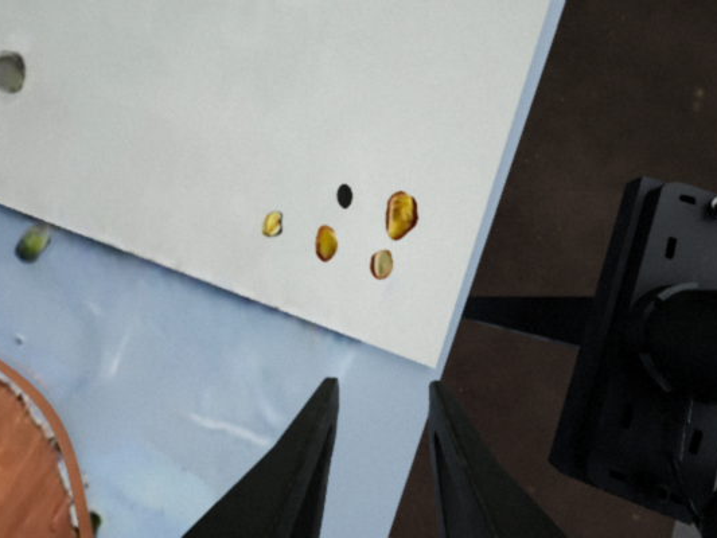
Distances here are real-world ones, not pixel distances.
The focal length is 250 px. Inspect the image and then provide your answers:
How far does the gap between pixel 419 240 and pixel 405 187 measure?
42mm

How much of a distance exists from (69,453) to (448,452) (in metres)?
0.29

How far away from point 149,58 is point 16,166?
141 millimetres

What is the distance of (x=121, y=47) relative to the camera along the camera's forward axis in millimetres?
225

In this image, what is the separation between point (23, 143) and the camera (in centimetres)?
22.4

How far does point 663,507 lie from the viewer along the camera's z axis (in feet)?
0.45

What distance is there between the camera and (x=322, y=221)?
0.19 meters

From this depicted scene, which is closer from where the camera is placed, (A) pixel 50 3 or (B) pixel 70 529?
(B) pixel 70 529

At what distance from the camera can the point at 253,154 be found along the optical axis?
20.3 cm

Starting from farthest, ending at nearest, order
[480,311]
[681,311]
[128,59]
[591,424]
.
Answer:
1. [480,311]
2. [128,59]
3. [591,424]
4. [681,311]

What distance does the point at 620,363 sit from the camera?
0.484 ft

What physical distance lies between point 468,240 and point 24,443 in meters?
0.36

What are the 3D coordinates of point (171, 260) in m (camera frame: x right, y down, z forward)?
(-0.142, -0.007, 0.200)

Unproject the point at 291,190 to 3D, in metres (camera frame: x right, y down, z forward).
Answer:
(-0.051, -0.061, 0.197)

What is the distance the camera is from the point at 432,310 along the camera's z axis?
0.18 metres

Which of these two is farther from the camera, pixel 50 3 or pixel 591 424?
pixel 50 3

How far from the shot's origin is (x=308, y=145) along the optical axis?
7.86 inches
